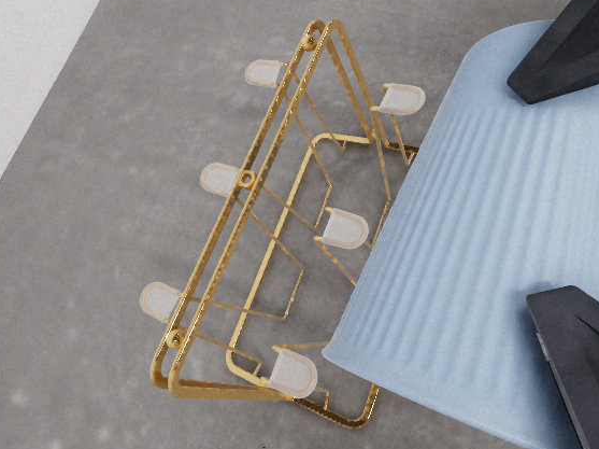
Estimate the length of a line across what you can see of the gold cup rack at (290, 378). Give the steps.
True size ≈ 25.6 cm
Opposite edges: (250, 399), (316, 19)
Size in the image = √((316 - 250)² + (399 - 19)²) = 386 px
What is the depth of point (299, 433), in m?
0.357
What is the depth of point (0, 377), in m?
0.477
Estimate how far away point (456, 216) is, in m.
0.112
